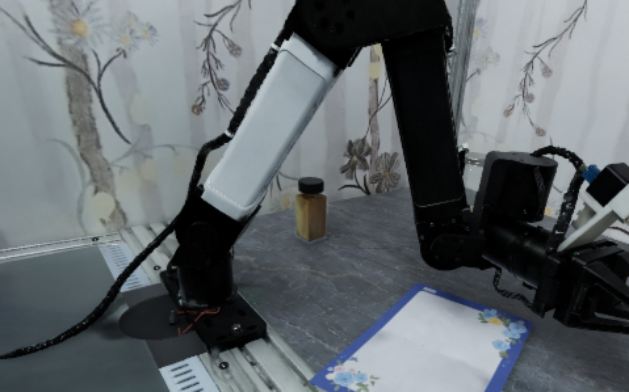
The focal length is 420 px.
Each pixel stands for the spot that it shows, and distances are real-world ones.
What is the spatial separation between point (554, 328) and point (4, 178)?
2.660 ft

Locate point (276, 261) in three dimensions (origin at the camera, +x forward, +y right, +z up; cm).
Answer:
(68.5, -5.1, -11.4)

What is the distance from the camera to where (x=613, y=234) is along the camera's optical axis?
0.810m

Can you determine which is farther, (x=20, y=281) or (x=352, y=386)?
(x=20, y=281)

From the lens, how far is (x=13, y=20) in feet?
2.231

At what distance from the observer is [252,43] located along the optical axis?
0.850m

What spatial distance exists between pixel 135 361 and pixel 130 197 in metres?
0.408

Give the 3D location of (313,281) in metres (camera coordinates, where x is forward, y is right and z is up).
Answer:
(0.623, 0.007, -0.134)

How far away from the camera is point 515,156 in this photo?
43.1cm

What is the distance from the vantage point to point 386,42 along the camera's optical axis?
0.398 m

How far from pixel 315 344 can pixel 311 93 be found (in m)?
0.275

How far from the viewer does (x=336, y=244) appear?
74.6 centimetres

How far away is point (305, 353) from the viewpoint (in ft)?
1.524

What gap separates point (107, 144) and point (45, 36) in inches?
6.36

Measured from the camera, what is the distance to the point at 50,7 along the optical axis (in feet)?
2.286
